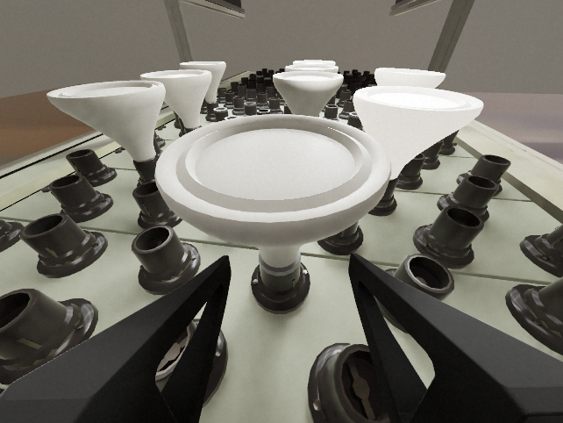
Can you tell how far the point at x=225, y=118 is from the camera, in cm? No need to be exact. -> 46 cm
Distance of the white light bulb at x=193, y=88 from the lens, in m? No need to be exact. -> 0.34 m
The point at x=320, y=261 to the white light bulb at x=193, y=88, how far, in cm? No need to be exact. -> 36 cm
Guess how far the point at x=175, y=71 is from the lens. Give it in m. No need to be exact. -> 0.38 m
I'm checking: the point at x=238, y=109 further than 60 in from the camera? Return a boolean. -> false
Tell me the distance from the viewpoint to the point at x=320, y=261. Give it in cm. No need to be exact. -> 23 cm
